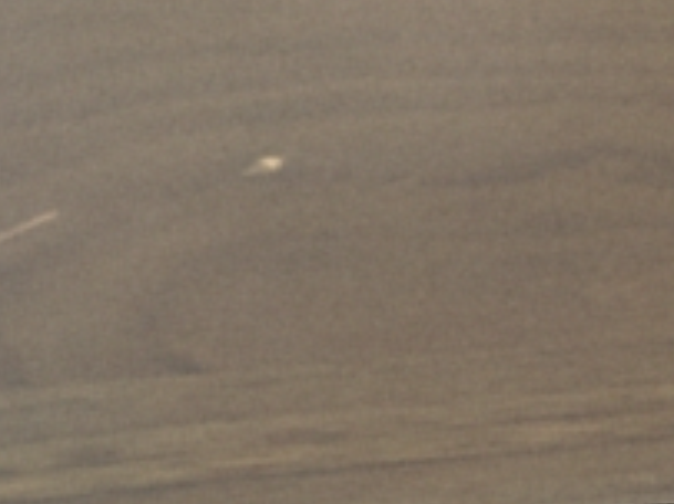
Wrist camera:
Camera-to-pixel (433, 74) range? Use inches. Use a full sentence.
Looking through the camera, pixel (433, 74) is about 9.6 inches away.

Depth estimate for pixel (635, 157), please. Use inches. Use a full sentence.
From the lens, pixel (635, 157) is about 9.9 inches away.

Estimate how far from the lens pixel (131, 409) is. Use inches. Use a full sentence.
From the viewpoint of this photo, pixel (131, 409) is 10.9 inches away.

Give me the direct distance from pixel (635, 157) to pixel (363, 270). Use inches. Use a full sentence.
Pixel (363, 270) lies at a distance from pixel (635, 157) of about 1.6 inches.

If I'm looking through this camera, how far away is pixel (177, 223)? Use inches. Use a full sentence.
Pixel (177, 223) has a depth from the camera of 10.2 inches.

Please tell me the depth of pixel (363, 270) as seen from the camera. Use inches. Use a full sentence.
In this image, the depth of pixel (363, 270) is roughly 10.3 inches.

i need the depth for pixel (117, 402)
Use inches. Use a full sentence.
The depth of pixel (117, 402) is 10.9 inches.

What distance separates pixel (131, 409) from pixel (433, 74)? Use inches. Use a full sentence.
Going straight from pixel (131, 409) to pixel (433, 74) covers 2.7 inches.

